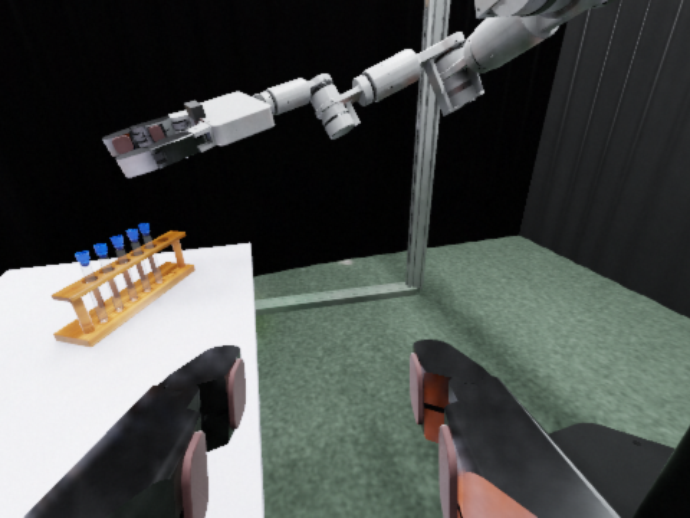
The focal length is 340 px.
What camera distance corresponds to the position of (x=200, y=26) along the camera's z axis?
132.8cm

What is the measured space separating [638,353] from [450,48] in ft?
4.23

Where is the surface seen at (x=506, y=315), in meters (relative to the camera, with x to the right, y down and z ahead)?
(0.710, 0.249, 1.502)

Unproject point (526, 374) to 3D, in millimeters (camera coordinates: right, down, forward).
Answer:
(632, 402, 1191)

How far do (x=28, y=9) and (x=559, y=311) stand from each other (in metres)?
2.41

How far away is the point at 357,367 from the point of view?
1.23 m

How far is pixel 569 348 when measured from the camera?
130.7 cm

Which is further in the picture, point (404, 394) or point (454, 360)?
point (404, 394)

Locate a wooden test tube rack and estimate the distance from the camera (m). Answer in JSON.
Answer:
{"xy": [74, 334], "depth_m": 0.465}

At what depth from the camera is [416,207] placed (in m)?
1.48

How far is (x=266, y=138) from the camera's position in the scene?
1.60 meters

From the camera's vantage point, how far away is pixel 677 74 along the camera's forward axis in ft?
4.58

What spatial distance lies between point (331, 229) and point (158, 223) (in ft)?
2.90

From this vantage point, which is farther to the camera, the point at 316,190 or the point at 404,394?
the point at 316,190

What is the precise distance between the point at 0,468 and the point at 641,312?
201.7 cm

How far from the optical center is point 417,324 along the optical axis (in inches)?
57.27

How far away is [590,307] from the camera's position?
1553 mm

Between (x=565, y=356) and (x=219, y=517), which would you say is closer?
(x=219, y=517)
